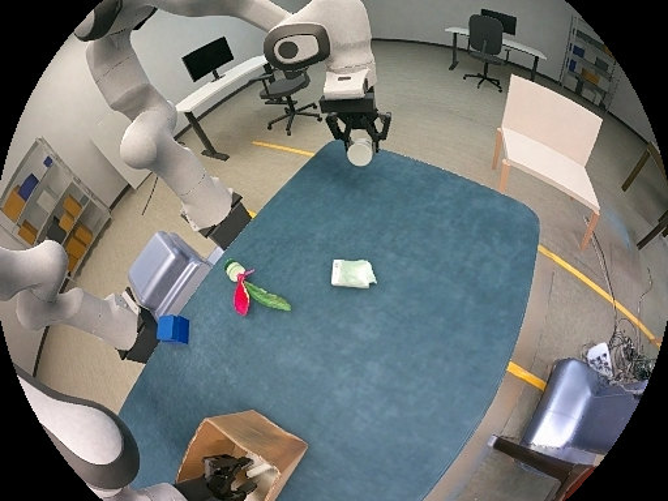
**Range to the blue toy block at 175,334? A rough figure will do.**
0.44 m

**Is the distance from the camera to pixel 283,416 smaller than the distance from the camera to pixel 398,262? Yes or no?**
yes

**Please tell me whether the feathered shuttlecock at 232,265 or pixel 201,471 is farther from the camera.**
the feathered shuttlecock at 232,265

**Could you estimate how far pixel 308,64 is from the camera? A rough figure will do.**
0.29 m

